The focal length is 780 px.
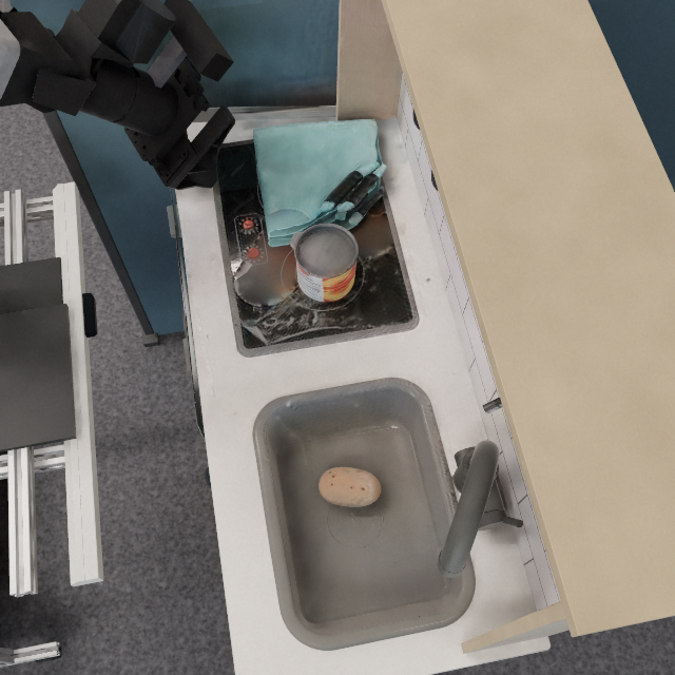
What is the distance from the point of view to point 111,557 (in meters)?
1.344

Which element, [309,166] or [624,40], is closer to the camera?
[309,166]

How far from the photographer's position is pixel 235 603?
0.708 meters

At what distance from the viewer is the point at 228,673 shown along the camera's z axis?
1.270m

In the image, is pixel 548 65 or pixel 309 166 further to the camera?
pixel 309 166

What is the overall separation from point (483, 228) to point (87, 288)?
1324 mm

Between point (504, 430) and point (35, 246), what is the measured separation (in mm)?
1209

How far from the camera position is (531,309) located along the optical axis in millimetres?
355

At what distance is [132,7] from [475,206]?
43.2cm

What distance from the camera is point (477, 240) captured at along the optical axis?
1.215 ft

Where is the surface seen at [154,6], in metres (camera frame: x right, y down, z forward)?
(-0.161, -0.290, 0.684)

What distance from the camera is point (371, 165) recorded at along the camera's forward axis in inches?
34.66

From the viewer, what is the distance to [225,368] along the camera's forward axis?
2.646 ft

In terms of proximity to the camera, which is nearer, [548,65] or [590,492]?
[590,492]

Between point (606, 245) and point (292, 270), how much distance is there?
515mm

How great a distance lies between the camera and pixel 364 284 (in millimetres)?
848

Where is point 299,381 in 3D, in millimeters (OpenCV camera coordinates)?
(-40, 45, 802)
